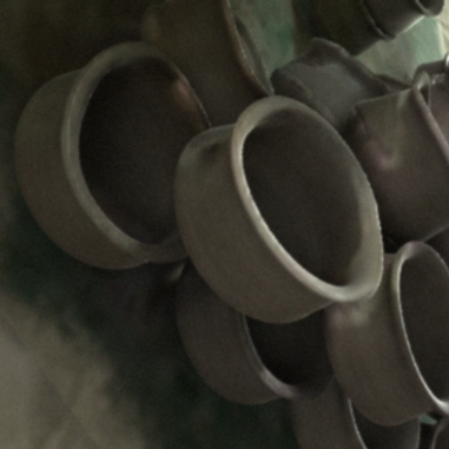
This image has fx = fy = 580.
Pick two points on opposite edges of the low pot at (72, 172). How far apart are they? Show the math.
Actual size: about 18.9 cm
Edges: (90, 264), (128, 41)
Size in pixels = sqrt((128 - 90)^2 + (264 - 41)^2) = 226 px
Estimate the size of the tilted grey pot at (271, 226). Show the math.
Actual size: about 16.8 cm
Edges: (242, 112), (309, 313)
Size in pixels = sqrt((309 - 242)^2 + (313 - 112)^2) = 212 px
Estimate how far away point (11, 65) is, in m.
0.518
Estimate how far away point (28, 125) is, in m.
0.461
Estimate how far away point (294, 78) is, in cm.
72.1
